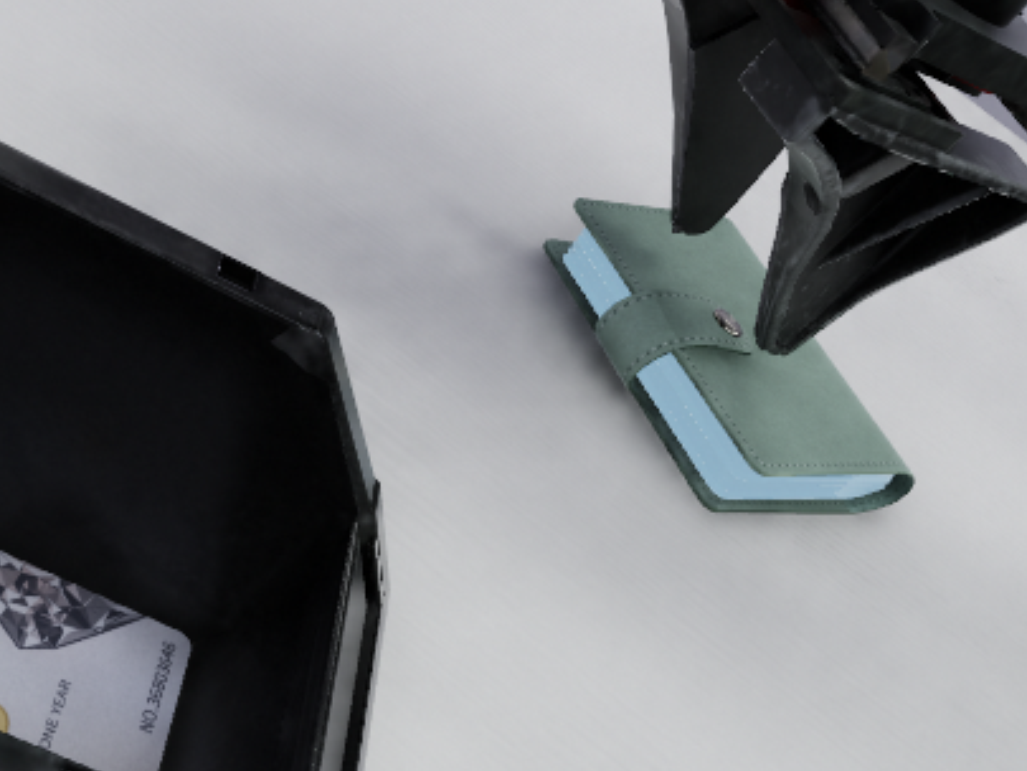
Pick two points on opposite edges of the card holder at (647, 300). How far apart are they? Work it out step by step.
Real span ≈ 11.1 cm
Opposite edges: (601, 200), (825, 514)
Span in the image = √((825 − 601)² + (514 − 200)²) = 386 px
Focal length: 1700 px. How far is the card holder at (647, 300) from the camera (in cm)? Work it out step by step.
Distance from the camera = focal length × real span / span in the image = 1700 × 11.1 / 386 = 48.9 cm
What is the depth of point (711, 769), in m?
0.387
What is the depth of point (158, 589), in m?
0.321
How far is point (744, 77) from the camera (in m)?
0.357
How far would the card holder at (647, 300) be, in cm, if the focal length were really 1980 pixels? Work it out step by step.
Distance from the camera = focal length × real span / span in the image = 1980 × 11.1 / 386 = 56.9 cm
